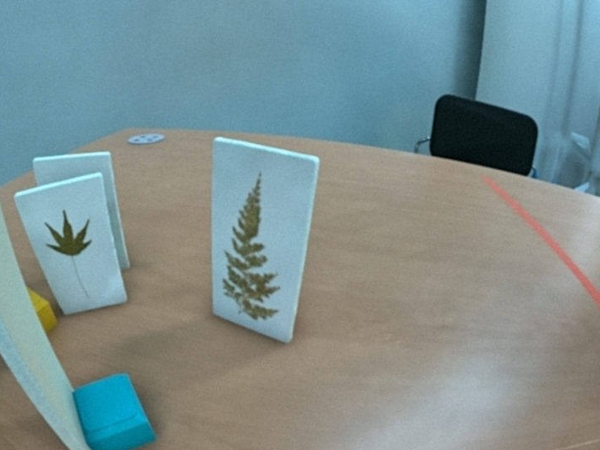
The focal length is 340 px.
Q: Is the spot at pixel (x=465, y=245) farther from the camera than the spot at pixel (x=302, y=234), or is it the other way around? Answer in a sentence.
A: When the spot at pixel (x=465, y=245) and the spot at pixel (x=302, y=234) are compared by camera distance, the farther is the spot at pixel (x=465, y=245).
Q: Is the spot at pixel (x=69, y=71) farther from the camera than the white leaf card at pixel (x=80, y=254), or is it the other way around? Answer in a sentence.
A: When the spot at pixel (x=69, y=71) and the white leaf card at pixel (x=80, y=254) are compared by camera distance, the farther is the spot at pixel (x=69, y=71).
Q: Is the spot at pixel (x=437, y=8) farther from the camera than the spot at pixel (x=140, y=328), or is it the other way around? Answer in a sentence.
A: When the spot at pixel (x=437, y=8) and the spot at pixel (x=140, y=328) are compared by camera distance, the farther is the spot at pixel (x=437, y=8).
